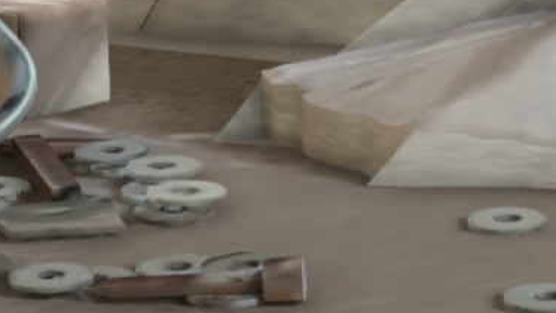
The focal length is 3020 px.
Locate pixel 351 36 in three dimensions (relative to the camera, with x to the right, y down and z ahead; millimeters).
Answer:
(30, -50, 1248)

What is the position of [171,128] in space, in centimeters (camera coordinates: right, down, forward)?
(-4.0, -1.1, 112.6)

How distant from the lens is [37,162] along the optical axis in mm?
1053

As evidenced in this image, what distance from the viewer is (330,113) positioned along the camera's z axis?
3.494 ft

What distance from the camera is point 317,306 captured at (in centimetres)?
91.6

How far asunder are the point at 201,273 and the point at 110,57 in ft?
1.09

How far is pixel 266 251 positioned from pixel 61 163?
4.33 inches

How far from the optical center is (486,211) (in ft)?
3.28

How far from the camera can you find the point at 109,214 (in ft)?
3.29

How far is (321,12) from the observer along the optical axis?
1.25 metres

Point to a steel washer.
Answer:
(529,303)

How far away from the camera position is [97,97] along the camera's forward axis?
1159 millimetres

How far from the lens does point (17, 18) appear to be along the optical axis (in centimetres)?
112.8

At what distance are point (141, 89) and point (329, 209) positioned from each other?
18.8cm

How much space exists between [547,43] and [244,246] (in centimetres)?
15.2

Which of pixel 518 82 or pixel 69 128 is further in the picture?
pixel 69 128

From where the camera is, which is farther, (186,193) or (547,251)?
(186,193)

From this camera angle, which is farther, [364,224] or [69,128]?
[69,128]
